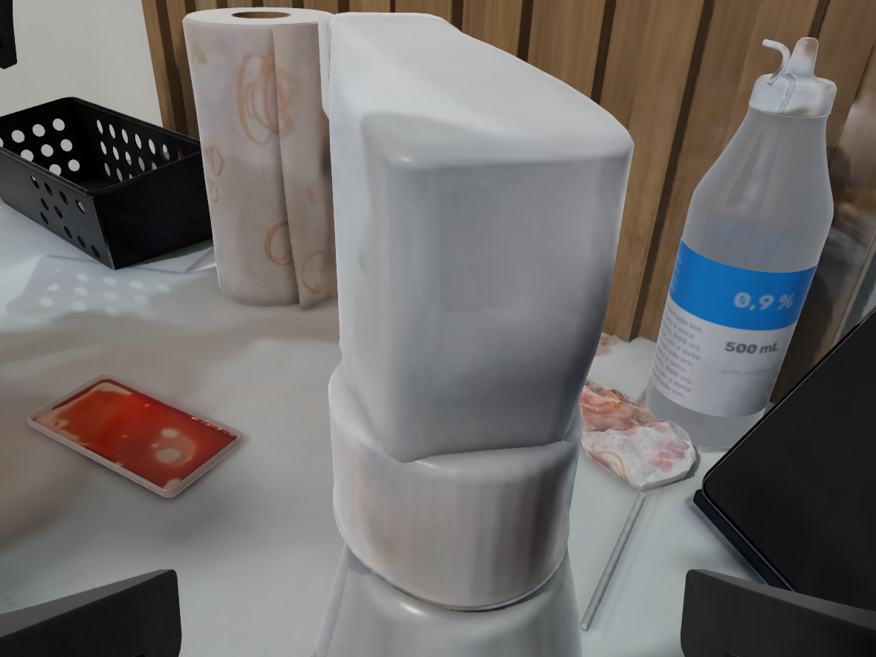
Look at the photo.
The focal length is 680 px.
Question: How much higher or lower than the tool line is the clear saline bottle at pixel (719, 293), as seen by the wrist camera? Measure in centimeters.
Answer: Up by 2.1 centimeters

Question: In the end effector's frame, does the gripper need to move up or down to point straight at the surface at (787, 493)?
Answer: Down

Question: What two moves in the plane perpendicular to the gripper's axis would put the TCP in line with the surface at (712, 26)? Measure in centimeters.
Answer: Right by 17.6 centimeters, then up by 16.9 centimeters

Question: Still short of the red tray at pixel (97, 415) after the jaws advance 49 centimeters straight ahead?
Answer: Nope

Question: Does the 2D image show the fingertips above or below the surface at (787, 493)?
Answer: Below

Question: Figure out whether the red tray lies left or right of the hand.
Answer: Left

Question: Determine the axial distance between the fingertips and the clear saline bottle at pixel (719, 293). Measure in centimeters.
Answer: Around 25.3 centimeters

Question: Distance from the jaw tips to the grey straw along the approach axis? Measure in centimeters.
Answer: Around 22.3 centimeters

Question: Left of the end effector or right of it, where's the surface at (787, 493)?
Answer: Right

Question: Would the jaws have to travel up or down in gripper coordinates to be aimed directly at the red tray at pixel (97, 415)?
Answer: Down

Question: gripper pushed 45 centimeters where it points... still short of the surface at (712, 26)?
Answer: Nope

